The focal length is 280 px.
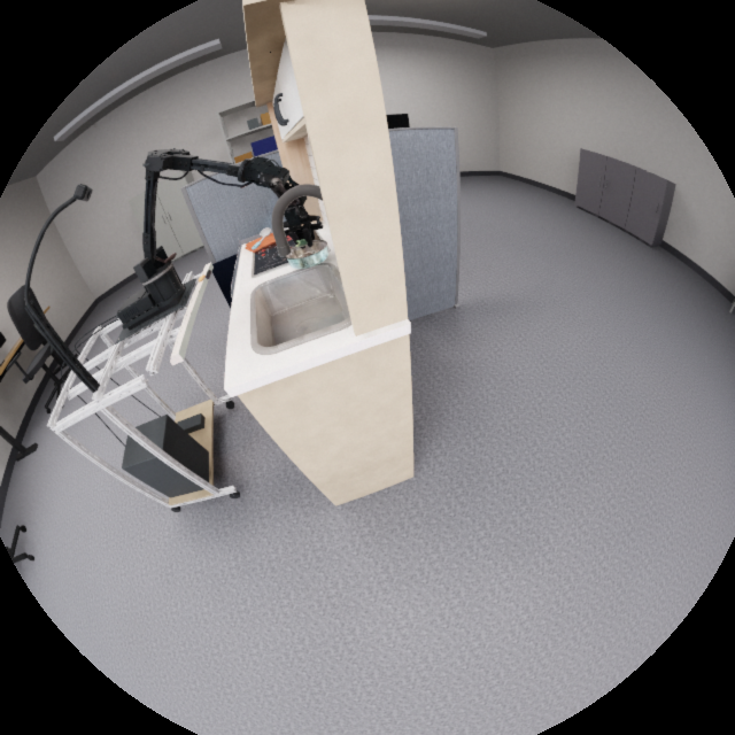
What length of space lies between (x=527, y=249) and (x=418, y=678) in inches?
99.98

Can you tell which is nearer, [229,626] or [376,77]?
[376,77]

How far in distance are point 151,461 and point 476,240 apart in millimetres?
2433

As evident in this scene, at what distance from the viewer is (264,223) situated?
33.24 inches

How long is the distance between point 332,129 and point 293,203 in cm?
28.4

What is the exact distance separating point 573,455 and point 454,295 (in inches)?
37.48

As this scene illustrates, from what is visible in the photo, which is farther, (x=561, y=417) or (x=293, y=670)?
(x=561, y=417)

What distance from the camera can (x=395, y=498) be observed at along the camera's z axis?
0.819 metres

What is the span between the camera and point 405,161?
2.731 feet

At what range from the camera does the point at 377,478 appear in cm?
76.3

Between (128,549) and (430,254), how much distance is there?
190.7cm

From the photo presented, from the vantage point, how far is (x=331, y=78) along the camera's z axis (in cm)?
15.6

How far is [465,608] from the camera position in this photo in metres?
0.544

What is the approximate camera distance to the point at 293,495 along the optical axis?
868 mm

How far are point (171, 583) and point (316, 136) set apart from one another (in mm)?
1303

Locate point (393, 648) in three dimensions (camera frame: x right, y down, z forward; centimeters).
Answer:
(7.2, 78.0, 49.1)

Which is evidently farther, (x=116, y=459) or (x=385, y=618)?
(x=116, y=459)

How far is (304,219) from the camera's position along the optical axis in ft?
1.648

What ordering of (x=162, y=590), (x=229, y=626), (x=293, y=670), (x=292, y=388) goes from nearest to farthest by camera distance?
(x=292, y=388) → (x=293, y=670) → (x=229, y=626) → (x=162, y=590)

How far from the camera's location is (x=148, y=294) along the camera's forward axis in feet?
1.720

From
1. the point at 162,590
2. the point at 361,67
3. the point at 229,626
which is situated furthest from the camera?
the point at 162,590

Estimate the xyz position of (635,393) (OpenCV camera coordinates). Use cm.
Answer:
(124.1, 12.0, 86.2)

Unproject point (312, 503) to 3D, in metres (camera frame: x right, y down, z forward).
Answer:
(-0.182, 0.453, 0.842)
